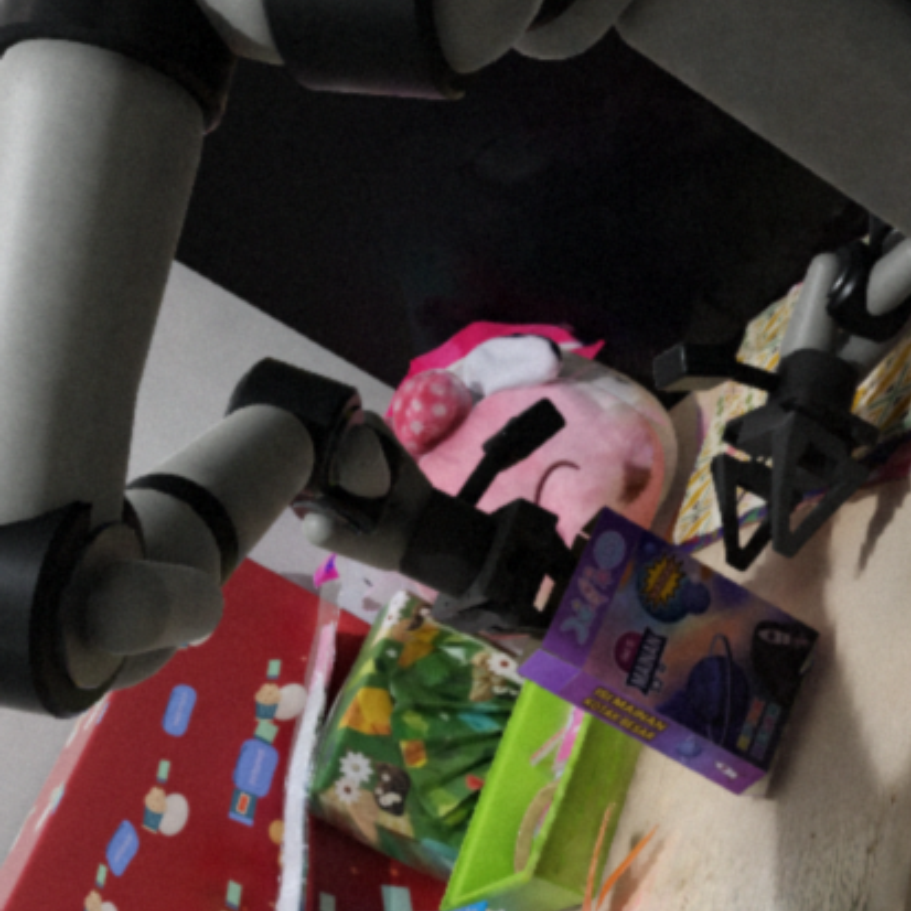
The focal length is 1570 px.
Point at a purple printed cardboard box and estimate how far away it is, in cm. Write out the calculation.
Pixel: (627, 620)
Endpoints: (553, 585), (793, 718)
Size in pixels = sqrt((793 - 553)^2 + (718 - 585)^2) = 274 px
Actual size: about 17.5 cm
Depth = focal length * actual size / size in pixels = 1570 * 17.5 / 274 = 100.3 cm
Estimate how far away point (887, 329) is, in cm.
105.2
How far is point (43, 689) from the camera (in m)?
0.557
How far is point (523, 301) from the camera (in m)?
1.507
